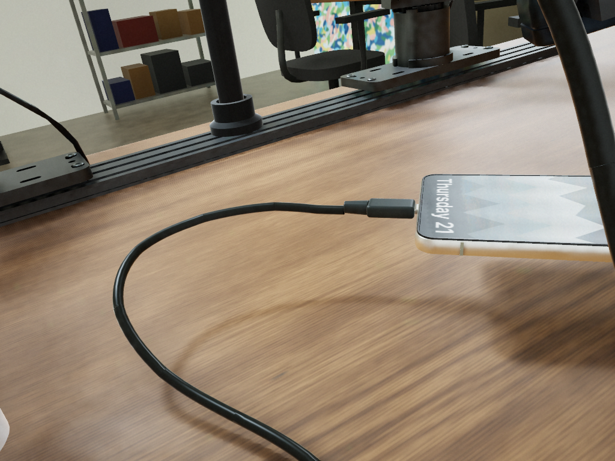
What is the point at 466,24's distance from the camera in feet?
5.189

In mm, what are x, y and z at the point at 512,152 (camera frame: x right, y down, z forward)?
(159, -60, 396)

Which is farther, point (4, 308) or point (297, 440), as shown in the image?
point (4, 308)

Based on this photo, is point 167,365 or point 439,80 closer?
point 167,365

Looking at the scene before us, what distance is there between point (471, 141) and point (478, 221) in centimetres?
24.3

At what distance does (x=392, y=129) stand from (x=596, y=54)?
0.364 meters

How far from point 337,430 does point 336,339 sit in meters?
0.050

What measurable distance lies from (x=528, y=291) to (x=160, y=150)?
0.362 meters

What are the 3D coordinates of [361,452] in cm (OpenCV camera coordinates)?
(1.8, 7.5, 17.3)

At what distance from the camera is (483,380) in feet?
0.636

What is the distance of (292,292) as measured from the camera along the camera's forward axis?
264 millimetres

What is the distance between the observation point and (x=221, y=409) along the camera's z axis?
181 millimetres

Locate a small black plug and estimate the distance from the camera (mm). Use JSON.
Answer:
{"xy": [376, 211], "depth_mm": 231}

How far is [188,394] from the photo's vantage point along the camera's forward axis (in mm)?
188

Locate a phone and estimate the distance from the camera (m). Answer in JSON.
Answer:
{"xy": [481, 225], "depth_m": 0.205}

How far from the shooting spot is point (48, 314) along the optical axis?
0.276m

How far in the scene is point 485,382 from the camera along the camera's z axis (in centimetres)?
19.3

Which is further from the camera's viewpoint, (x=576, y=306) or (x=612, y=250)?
(x=576, y=306)

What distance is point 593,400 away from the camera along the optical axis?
17.9 cm
